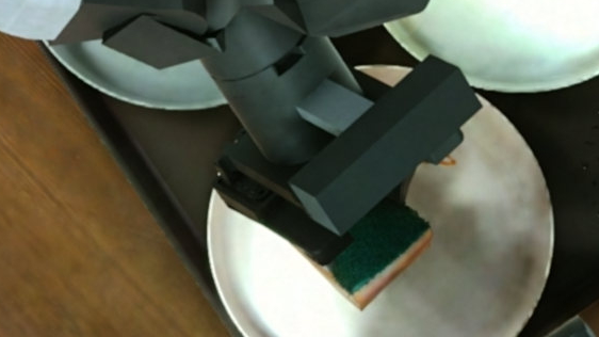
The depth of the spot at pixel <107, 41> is 4 ft.
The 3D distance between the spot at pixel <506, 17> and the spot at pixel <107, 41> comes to 1 ft.
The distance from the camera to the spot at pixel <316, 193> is 4 ft.
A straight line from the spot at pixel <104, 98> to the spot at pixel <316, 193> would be 1 ft long.
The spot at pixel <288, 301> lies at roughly 4 ft from the camera.
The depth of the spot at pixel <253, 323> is 4 ft.
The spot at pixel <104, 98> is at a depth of 5 ft.
